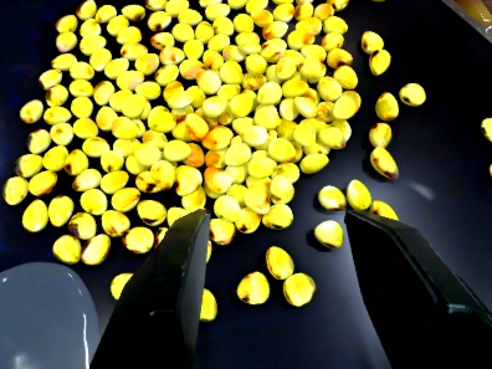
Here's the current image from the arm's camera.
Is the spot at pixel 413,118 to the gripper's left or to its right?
Right

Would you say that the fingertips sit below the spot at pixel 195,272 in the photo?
No

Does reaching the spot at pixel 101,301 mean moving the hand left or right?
Left

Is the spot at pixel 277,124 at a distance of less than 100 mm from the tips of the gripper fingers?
No

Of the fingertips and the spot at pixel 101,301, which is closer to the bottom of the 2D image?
The spot at pixel 101,301

